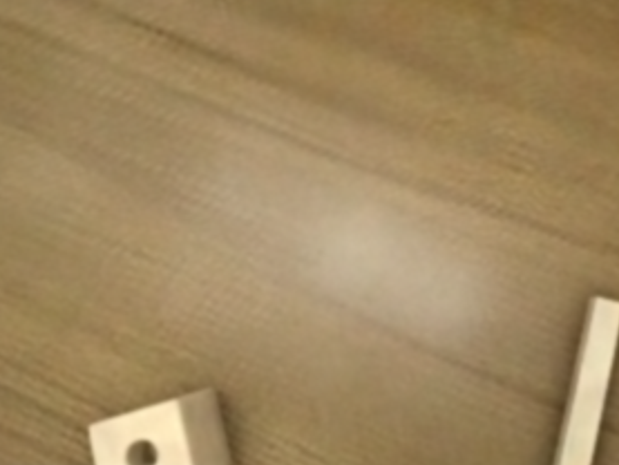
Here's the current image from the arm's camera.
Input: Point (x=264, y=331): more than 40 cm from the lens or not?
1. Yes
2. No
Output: 2
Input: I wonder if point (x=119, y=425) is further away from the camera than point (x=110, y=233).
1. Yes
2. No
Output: 2
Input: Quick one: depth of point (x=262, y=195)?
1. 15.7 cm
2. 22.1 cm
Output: 2
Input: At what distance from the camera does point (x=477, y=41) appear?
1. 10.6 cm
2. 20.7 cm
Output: 2
